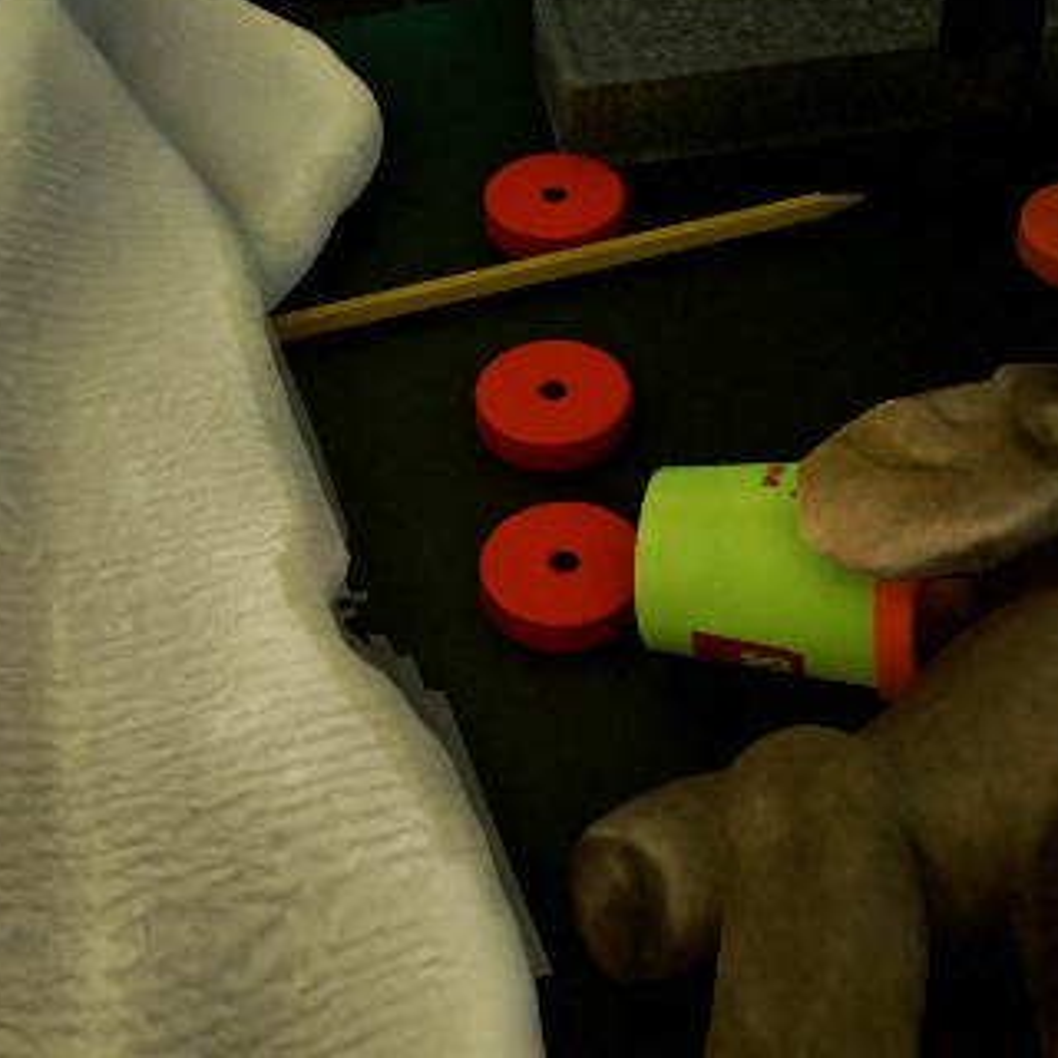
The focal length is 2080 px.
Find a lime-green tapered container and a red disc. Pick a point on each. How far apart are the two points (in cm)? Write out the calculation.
Lime-green tapered container: pixel (738, 524), depth ≈ 40.3 cm
Red disc: pixel (567, 193), depth ≈ 52.7 cm
Offset in the image plane ≈ 8.9 cm
Depth offset = 52.7 - 40.3 = 12.4 cm
Distance = sqrt(offset in the image plane^2 + depth offset^2) = sqrt(8.9^2 + 12.4^2) = 15.3 cm
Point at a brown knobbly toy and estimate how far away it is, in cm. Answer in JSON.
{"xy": [1036, 679], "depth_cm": 35.4}
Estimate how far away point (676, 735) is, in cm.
41.6
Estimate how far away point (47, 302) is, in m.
0.450
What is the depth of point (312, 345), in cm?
49.9
